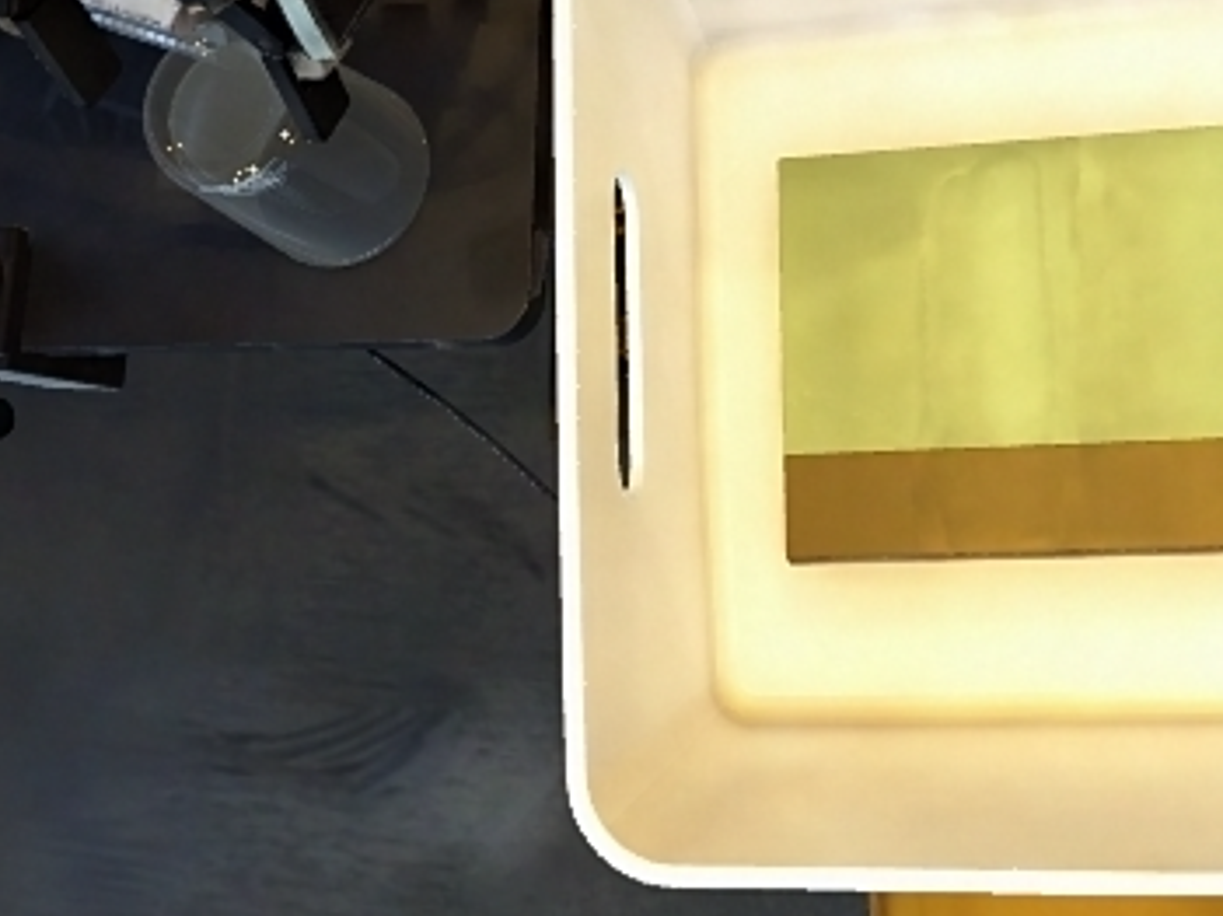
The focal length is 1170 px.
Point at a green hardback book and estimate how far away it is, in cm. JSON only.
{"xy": [1186, 312], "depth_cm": 39.9}
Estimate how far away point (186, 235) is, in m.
0.474
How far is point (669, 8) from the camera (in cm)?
41.9
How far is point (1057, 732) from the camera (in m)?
0.404
